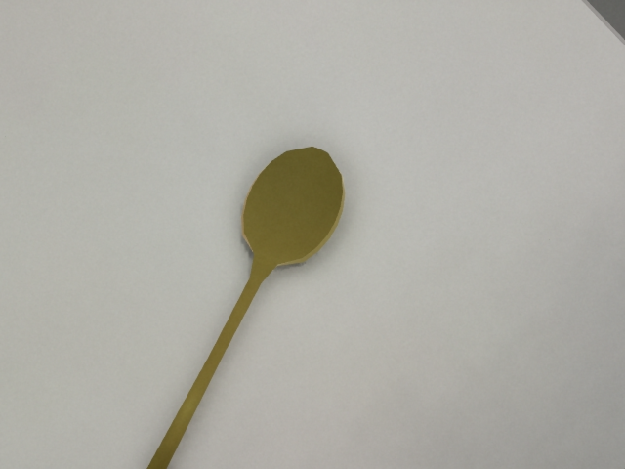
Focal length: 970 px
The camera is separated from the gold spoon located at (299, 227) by 245 mm.
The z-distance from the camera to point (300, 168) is 248 mm.
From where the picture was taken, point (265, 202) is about 246 mm away.
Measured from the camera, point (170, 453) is 218 mm away.
